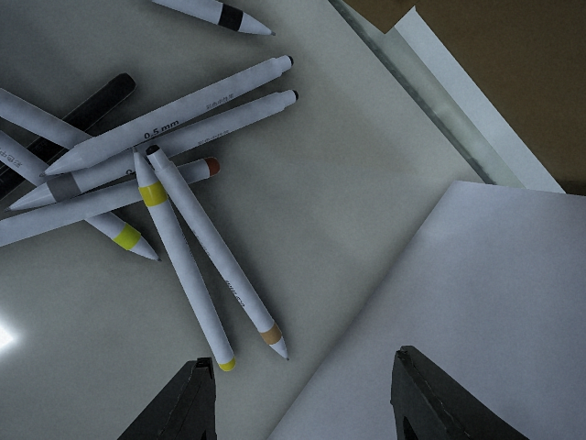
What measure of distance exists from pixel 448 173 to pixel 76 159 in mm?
204

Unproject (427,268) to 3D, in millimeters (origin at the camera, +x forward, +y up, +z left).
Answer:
(243, -26, -73)

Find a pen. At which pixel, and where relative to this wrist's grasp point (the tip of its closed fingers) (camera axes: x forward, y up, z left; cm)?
(170, 172), offset (9.7, 5.4, 5.5)

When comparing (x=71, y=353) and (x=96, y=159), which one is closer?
(x=96, y=159)

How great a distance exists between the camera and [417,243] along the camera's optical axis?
26.3 cm

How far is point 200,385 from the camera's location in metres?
0.083

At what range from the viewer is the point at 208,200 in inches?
8.98

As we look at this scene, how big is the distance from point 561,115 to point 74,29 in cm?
20.7

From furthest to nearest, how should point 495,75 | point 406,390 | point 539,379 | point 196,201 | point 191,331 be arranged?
point 191,331 → point 196,201 → point 495,75 → point 539,379 → point 406,390

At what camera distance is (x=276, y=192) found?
23.9cm

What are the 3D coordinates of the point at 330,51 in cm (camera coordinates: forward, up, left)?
(23.6, 8.9, -2.0)

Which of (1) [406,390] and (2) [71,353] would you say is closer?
(1) [406,390]

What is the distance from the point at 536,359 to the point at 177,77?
195 millimetres

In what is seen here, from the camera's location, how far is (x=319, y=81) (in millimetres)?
236

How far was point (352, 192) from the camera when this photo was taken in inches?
9.99

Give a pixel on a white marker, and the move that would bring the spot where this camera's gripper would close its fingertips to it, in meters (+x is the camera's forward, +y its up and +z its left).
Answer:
[197, 288], offset (0.118, 0.001, 0.048)

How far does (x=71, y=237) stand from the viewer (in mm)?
211

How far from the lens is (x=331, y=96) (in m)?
0.240

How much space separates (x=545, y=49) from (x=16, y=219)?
20.6 centimetres
